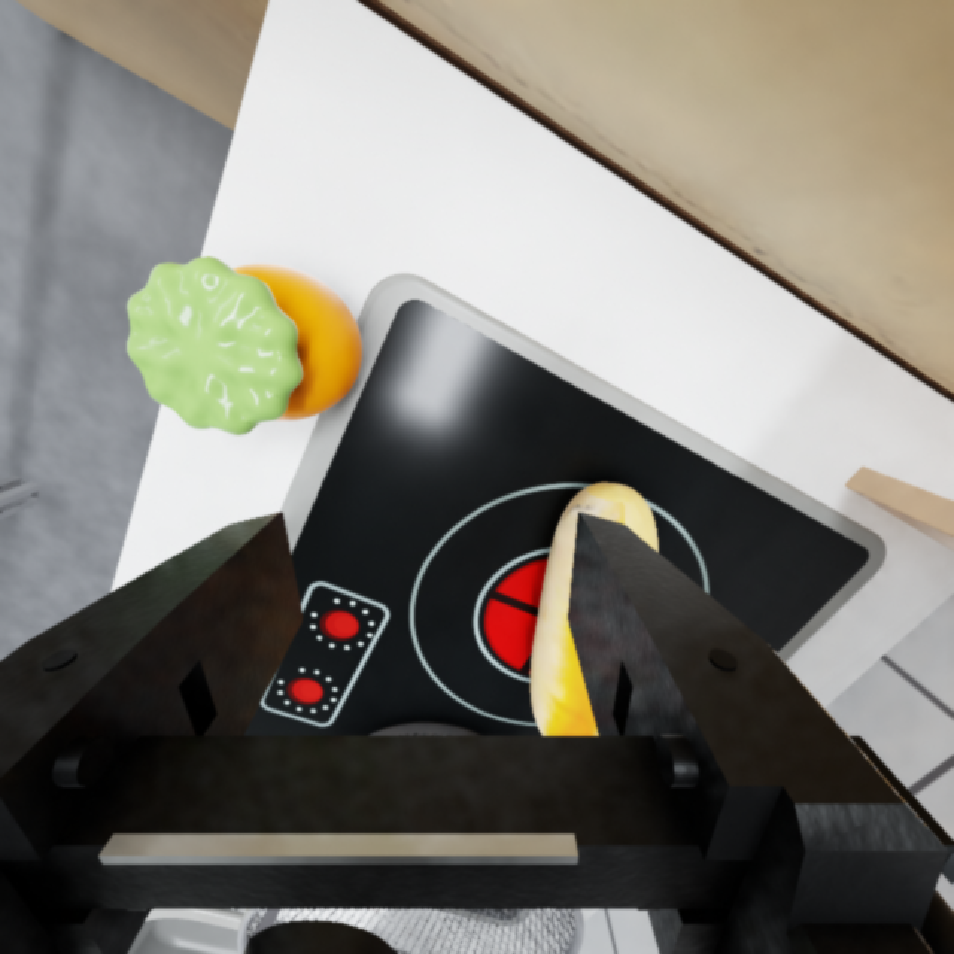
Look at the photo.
For the TCP to reach the grey mesh container at [579, 924], what translation is needed in the TCP frame? Answer in cm. Positive means right and up and forward. +4.4, -15.2, +0.7
How far above or below the gripper's pointing line is the orange green toy at [288, 328] in the wrist camera image? Answer in cm. Positive means up. +4.4
What left-right shift would put the TCP in line with the spot at [283, 117]? Answer in cm. Count right as positive. -4.2
The orange green toy at [288, 328], left of the hand or right of it? left
With respect to the gripper, is the spot at [623, 500] located on the left or on the right? right
Which way should the end effector shift to line up with the spot at [826, 515], left or right? right
In the picture from the camera on the wrist, what's the up/down difference between the spot at [283, 117] and the gripper's direction line? Answer in cm. Positive means up. +9.4
